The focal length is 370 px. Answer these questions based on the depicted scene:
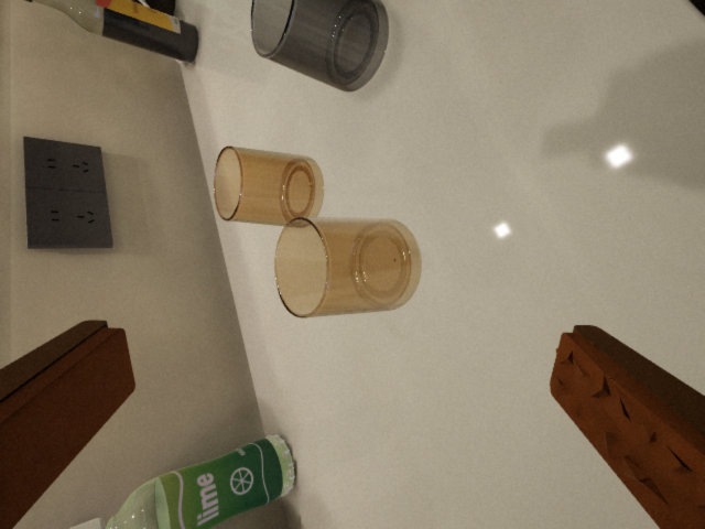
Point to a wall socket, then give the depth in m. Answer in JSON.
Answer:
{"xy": [72, 211], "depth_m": 0.491}

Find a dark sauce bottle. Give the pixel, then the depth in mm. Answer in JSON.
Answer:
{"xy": [105, 23], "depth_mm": 576}

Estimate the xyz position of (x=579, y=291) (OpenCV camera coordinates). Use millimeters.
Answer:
(125, 15, 201)

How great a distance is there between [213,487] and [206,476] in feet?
0.04

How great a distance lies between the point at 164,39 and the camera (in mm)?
627

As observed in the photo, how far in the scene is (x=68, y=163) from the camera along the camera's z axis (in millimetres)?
519

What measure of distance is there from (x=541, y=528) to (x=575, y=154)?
0.22 meters

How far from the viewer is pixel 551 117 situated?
8.26 inches

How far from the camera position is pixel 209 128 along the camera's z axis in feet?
2.08

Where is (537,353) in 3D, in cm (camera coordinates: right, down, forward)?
(11.1, 5.3, 22.0)

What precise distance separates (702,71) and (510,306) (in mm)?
143

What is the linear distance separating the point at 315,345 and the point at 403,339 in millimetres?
133

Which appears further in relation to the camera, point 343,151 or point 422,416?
point 343,151

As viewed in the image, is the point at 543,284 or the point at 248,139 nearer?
the point at 543,284

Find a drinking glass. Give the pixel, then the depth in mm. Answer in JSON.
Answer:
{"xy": [364, 279], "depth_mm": 246}

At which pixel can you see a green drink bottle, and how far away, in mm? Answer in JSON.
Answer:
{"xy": [267, 482], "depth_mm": 417}

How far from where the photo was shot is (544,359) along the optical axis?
0.711 ft

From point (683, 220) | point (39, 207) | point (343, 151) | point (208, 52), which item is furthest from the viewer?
point (208, 52)

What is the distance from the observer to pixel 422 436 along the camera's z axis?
0.952 feet

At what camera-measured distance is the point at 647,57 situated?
0.18m

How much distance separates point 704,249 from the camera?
0.534ft
